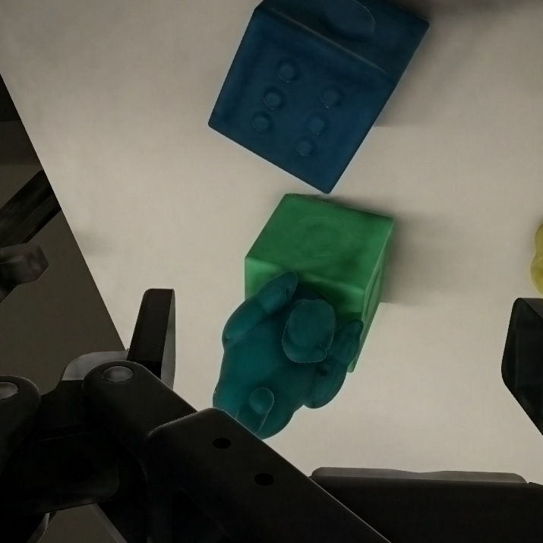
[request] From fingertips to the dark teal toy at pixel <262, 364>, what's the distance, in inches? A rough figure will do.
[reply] 4 inches
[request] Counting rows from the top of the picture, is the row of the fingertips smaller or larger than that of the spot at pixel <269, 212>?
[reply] Larger
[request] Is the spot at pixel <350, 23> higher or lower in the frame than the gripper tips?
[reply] Higher
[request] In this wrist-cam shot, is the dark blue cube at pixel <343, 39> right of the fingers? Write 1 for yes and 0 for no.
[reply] 1
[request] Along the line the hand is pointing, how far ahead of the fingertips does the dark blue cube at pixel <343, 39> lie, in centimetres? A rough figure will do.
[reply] 10 centimetres
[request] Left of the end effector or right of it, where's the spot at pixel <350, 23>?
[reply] Right
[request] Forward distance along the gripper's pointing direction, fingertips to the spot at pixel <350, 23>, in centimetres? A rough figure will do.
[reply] 10 centimetres
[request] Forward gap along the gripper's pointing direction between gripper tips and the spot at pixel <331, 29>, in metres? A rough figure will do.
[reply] 0.10 metres
